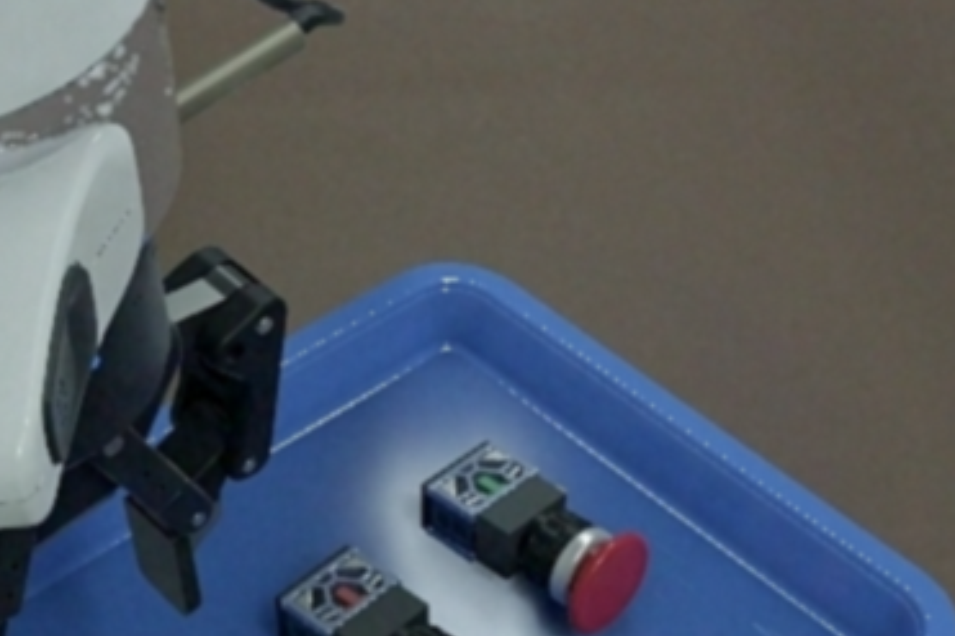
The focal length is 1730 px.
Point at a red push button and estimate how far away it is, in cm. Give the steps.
Pixel: (480, 508)
Opposite edges: (437, 473), (633, 599)
Span in pixels = sqrt((633 - 437)^2 + (599 - 473)^2) = 233 px
Actual span: about 8.2 cm
Distance = focal length * actual span / span in pixels = 1730 * 8.2 / 233 = 60.9 cm
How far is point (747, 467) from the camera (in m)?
0.632
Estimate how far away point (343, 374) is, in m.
0.676
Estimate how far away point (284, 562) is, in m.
0.621
